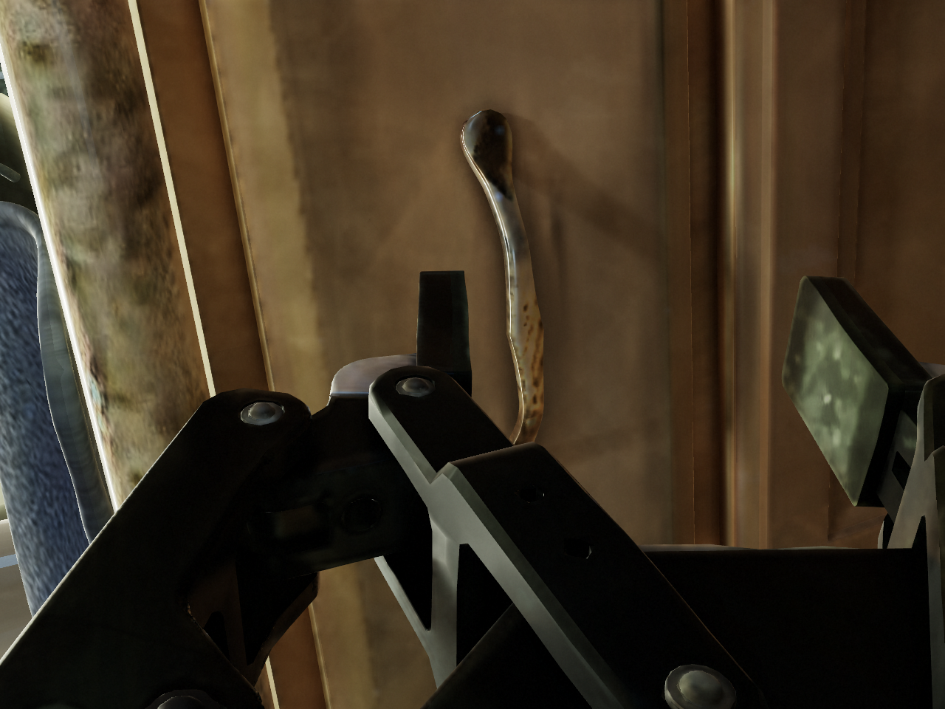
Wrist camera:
Does the spot at column 907, row 272 lie on the left-hand or right-hand side of the gripper?
Right
Should the jaws be shifted right to match up with the spot at column 906, row 188? Answer yes or no.
Yes
On which side, left or right, of the fingers is the spot at column 299, row 184?
Left
How far away along the pointing direction is the spot at column 299, row 184 from the gripper fingertips? Use centimeters. No need to be exact.
11 centimetres
tcp to the spot at column 906, row 188 along the approach axis, how far
Use centimeters. No need to be exact.
19 centimetres
How much reach is still needed along the approach axis to get level with the spot at column 907, row 272? Use centimeters. No need to be exact.
19 centimetres
